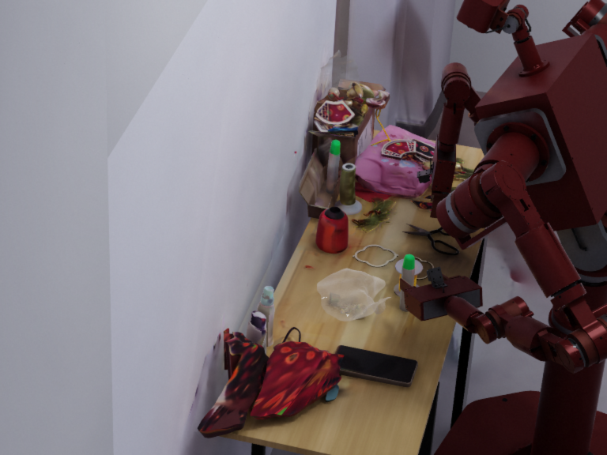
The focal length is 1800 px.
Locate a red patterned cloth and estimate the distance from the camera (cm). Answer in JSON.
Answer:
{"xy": [299, 379], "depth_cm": 359.7}

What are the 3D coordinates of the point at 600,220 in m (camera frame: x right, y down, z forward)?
(0.609, -0.014, 3.691)

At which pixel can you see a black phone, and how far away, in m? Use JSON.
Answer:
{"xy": [371, 366], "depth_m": 3.709}

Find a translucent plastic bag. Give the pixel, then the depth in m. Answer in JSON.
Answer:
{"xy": [339, 298], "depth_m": 3.835}

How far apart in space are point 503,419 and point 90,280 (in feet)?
6.120

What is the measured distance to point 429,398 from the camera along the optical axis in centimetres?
365.8

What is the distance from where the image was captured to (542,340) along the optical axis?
3359mm

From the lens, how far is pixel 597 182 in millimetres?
3627

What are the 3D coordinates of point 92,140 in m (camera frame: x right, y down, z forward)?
(-0.304, -0.126, 2.597)

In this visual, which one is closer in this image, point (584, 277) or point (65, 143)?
point (65, 143)

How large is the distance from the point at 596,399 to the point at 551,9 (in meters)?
2.173

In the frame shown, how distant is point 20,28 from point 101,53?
13.86 inches

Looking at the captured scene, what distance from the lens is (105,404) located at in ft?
9.571

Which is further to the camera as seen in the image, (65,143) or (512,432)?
(512,432)

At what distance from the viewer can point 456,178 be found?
170.33 inches

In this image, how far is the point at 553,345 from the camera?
130.80 inches

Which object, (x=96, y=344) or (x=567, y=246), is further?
(x=567, y=246)

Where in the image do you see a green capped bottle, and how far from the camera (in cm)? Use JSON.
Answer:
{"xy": [333, 172], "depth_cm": 421.5}

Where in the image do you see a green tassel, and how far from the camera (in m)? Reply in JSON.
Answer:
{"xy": [374, 219], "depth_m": 4.164}

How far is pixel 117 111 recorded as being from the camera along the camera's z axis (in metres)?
2.693

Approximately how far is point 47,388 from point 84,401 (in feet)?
0.684

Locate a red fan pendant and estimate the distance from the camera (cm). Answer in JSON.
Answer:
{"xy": [404, 153], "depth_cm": 427.0}

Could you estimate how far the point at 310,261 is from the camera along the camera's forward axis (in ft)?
13.222
